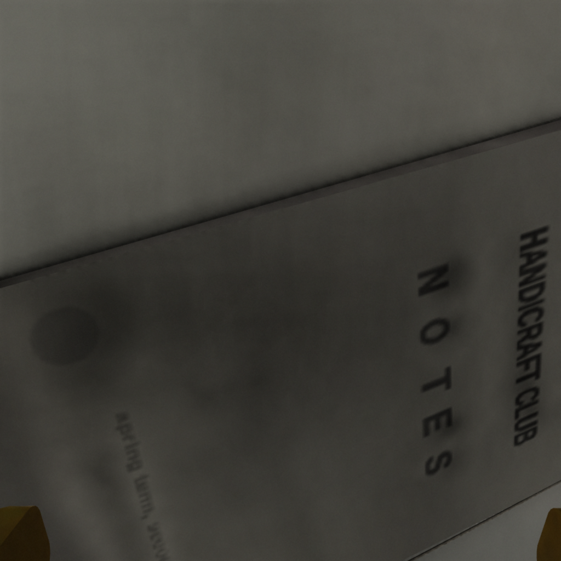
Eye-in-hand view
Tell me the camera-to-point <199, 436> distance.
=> 21.3 centimeters
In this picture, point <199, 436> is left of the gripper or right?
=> left
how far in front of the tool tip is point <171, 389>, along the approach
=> 8.3 centimeters
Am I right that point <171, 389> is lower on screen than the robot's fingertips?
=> no
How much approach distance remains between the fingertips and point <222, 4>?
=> 12.0 centimeters
